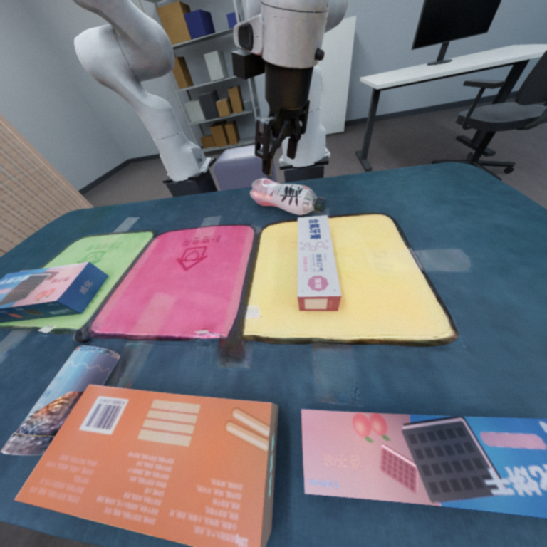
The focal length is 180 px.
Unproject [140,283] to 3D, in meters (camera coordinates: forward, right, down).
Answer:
(0.387, -0.282, 0.020)

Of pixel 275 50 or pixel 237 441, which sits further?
pixel 275 50

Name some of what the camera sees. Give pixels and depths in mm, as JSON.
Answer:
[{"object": "orange snack box", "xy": [202, 488], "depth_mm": 148}, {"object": "pink cloth", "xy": [186, 295], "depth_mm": 344}, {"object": "yellow cloth", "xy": [375, 248], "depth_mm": 344}, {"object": "green cloth", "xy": [115, 248], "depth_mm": 496}, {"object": "drink bottle", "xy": [263, 192], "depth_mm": 467}]

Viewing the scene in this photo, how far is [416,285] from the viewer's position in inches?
11.12

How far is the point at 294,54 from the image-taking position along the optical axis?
0.244 metres

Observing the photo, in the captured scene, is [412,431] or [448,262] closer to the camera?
[412,431]

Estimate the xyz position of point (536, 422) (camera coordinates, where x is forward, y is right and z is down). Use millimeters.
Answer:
(145, 210, 119)

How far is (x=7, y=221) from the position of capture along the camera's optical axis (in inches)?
31.01

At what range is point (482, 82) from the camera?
1264mm

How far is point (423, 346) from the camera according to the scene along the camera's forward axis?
9.03 inches

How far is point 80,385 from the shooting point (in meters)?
0.229

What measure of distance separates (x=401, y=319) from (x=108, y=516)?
0.354 m

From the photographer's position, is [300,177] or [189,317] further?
[300,177]

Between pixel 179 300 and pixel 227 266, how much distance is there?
11.1 centimetres

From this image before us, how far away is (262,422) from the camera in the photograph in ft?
0.555

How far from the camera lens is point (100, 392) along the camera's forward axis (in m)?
0.210

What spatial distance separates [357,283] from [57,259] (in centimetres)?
76.9

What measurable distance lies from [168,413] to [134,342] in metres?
0.172
